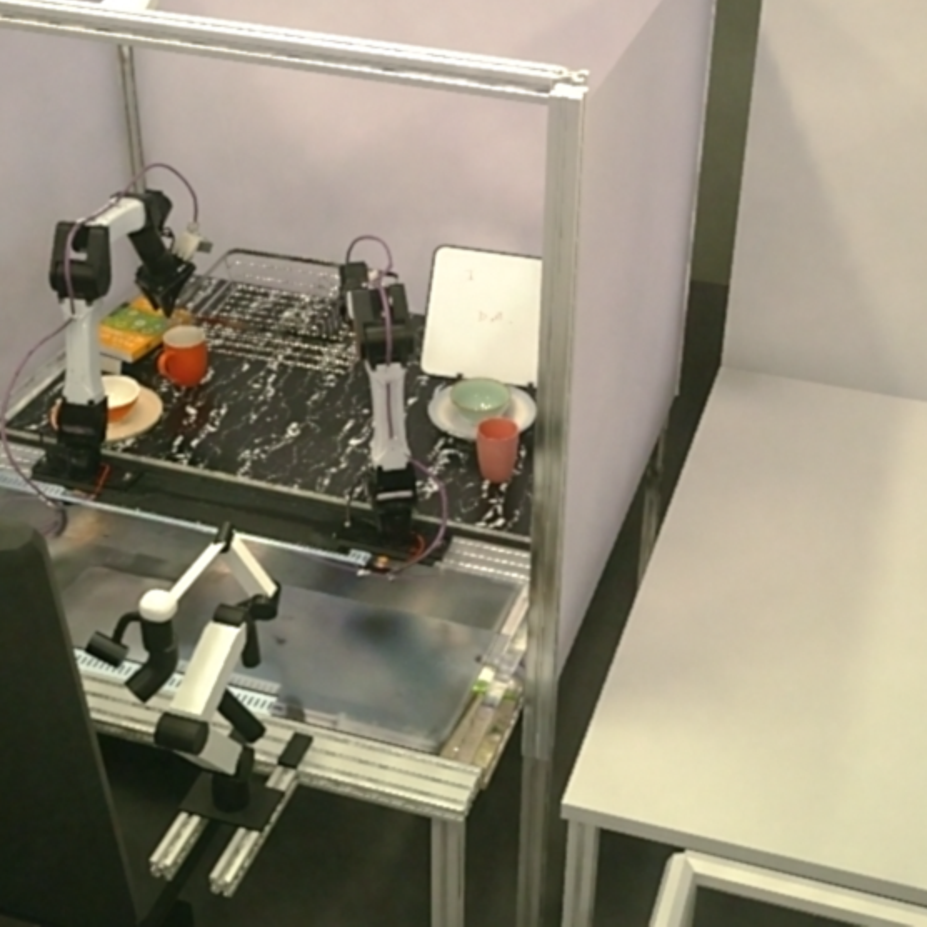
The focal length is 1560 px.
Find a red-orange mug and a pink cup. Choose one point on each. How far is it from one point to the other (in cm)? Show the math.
Red-orange mug: pixel (184, 374), depth: about 315.1 cm
Pink cup: pixel (497, 457), depth: about 288.2 cm
Gap in the image plane: about 65.7 cm
Depth gap = 315.1 - 288.2 = 26.9 cm
Straight-line distance = sqrt(gap in the image plane^2 + depth gap^2) = sqrt(65.7^2 + 26.9^2) = 71.0 cm
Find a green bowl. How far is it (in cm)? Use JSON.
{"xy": [492, 402], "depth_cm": 311.2}
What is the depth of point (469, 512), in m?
2.846
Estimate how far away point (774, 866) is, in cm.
221.5
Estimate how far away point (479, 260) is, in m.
3.267
